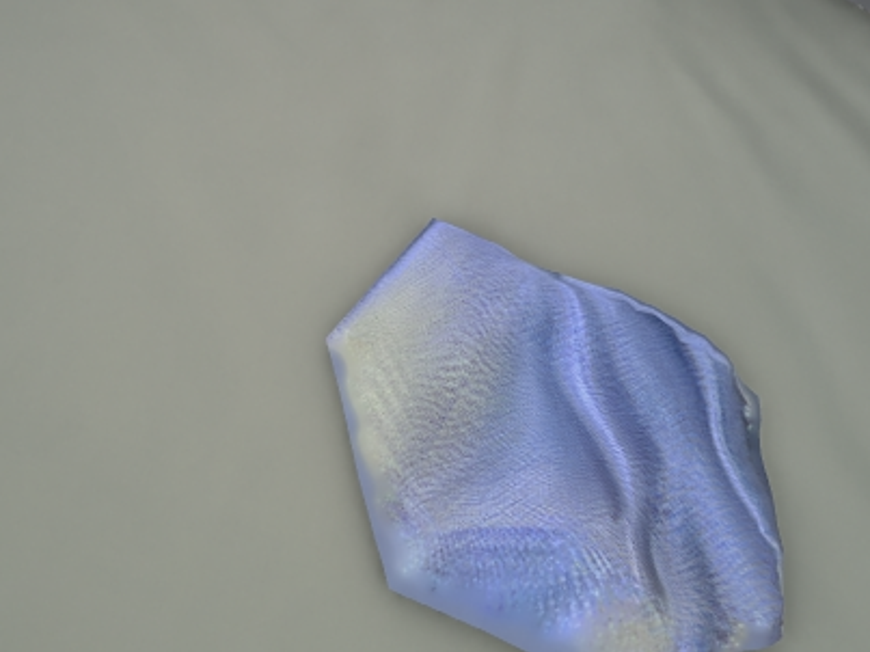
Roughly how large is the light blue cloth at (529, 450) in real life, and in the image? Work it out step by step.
True size ≈ 15.5 cm
Opposite edges: (328, 346), (783, 583)
Apparent size = √((783 − 328)² + (583 − 346)²) = 513 px
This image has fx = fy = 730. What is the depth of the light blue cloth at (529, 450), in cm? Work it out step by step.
Distance = focal length × true size / apparent size = 730 × 15.5 / 513 = 22.1 cm
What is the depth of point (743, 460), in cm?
23.9
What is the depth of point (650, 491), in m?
0.224
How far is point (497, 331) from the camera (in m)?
0.248
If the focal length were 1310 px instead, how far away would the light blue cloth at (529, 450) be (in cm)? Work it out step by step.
Distance = focal length × true size / apparent size = 1310 × 15.5 / 513 = 39.6 cm
